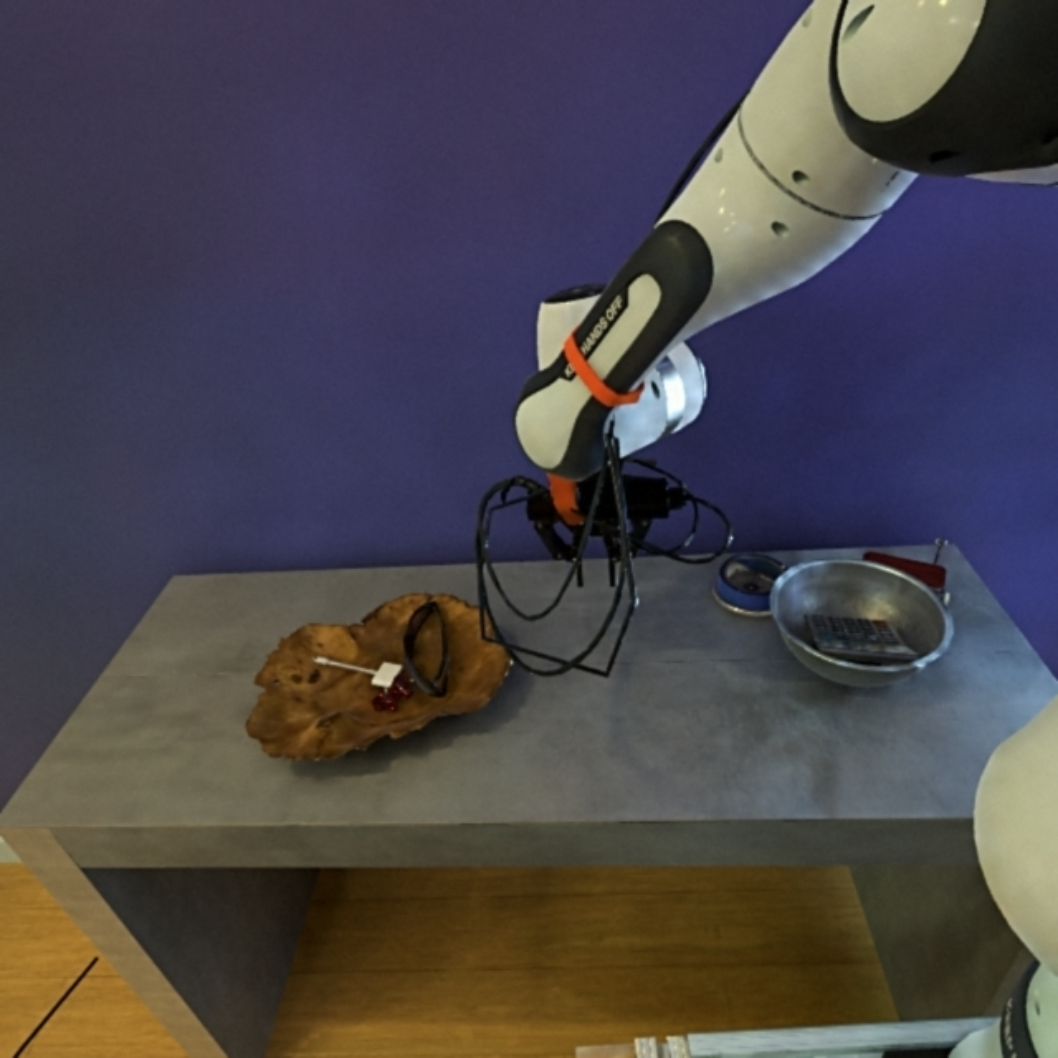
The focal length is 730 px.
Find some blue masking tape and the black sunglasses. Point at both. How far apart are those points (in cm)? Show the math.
Blue masking tape: pixel (777, 567), depth ~ 100.0 cm
Black sunglasses: pixel (407, 645), depth ~ 91.9 cm
Offset in the image plane ~ 50.5 cm
Depth offset = 100.0 - 91.9 = 8.1 cm
Straight-line distance = sqrt(offset in the image plane**2 + depth offset**2) = sqrt(50.5**2 + 8.1**2) = 51.1 cm
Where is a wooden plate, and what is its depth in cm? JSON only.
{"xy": [326, 713], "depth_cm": 86.3}
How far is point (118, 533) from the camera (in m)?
1.121
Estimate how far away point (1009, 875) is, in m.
0.259
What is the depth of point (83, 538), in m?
1.127
